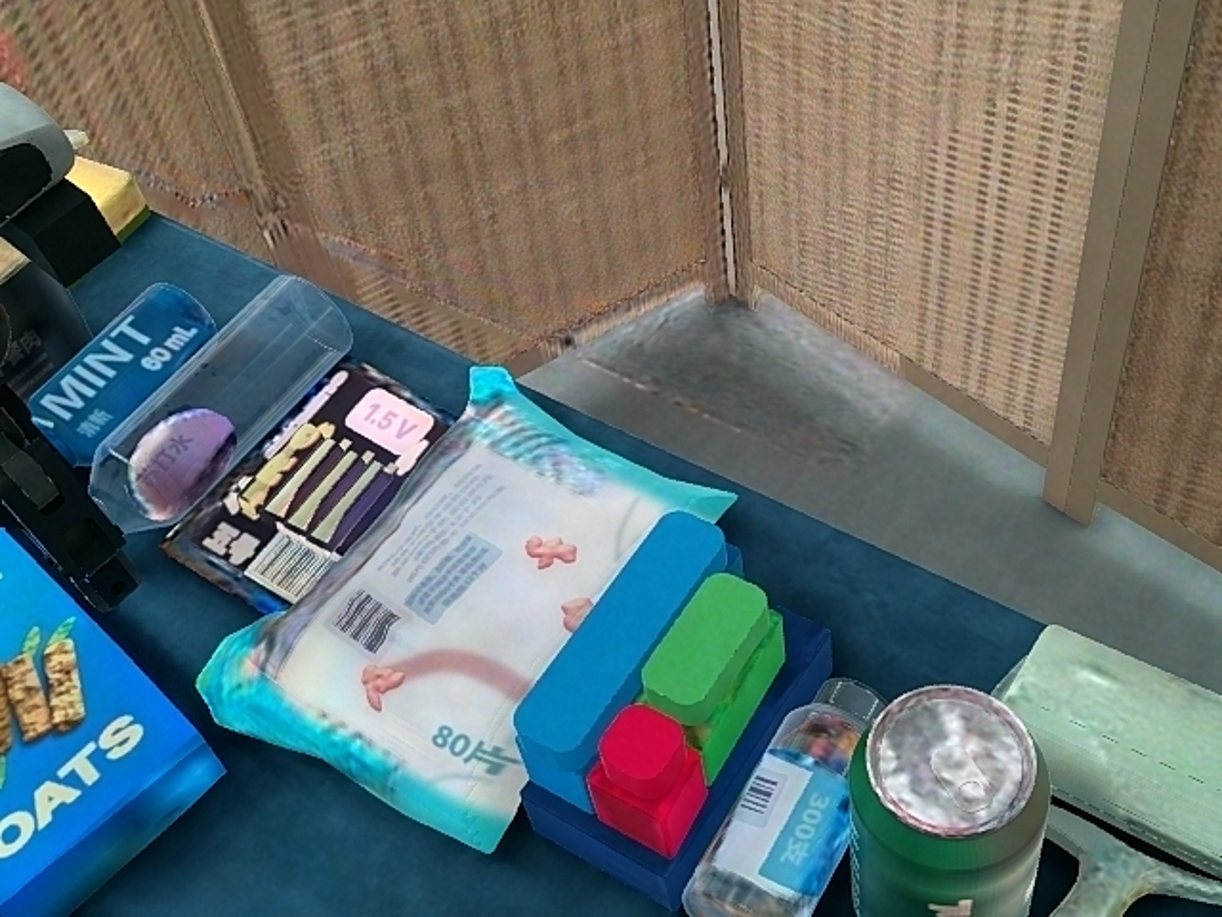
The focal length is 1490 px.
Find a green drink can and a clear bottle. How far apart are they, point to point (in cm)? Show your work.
Green drink can: pixel (942, 809), depth ≈ 46.6 cm
Clear bottle: pixel (298, 335), depth ≈ 73.7 cm
Difference across the image ≈ 30.8 cm
Depth difference = 73.7 - 46.6 = 27.1 cm
Straight-line distance = √(difference across the image² + depth difference²) = √(30.8² + 27.1²) = 41.0 cm
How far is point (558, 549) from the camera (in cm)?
61.8
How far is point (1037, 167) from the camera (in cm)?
128.1
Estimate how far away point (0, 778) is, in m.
0.606
